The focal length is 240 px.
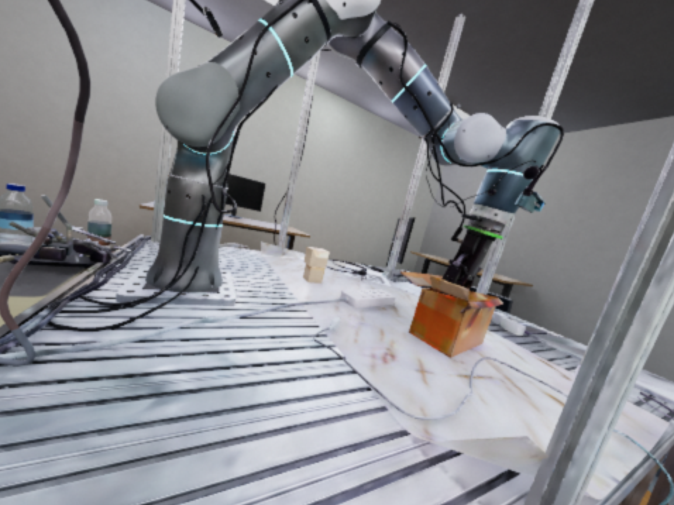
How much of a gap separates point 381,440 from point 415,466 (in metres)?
0.044

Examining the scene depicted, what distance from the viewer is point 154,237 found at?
0.921 metres

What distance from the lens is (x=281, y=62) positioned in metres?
0.468

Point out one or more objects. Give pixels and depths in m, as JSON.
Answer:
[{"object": "cardboard box", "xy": [471, 319], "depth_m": 0.569}]

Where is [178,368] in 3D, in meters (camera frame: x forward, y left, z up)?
(0.324, 0.221, -0.162)

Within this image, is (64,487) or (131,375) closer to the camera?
(64,487)

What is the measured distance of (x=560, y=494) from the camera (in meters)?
0.233

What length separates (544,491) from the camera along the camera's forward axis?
0.814 ft

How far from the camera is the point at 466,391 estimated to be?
438 mm

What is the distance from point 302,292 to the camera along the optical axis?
0.751m

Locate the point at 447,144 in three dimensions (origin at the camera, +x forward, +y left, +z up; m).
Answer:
(0.596, -0.261, 0.254)

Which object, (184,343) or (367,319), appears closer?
(184,343)

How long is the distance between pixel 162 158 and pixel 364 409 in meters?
1.046

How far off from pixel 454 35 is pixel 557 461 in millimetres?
1524

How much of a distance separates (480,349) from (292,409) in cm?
55.3

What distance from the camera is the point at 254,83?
1.515 ft

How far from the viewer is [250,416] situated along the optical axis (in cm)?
27.9

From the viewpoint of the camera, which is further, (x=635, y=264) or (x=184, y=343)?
(x=184, y=343)
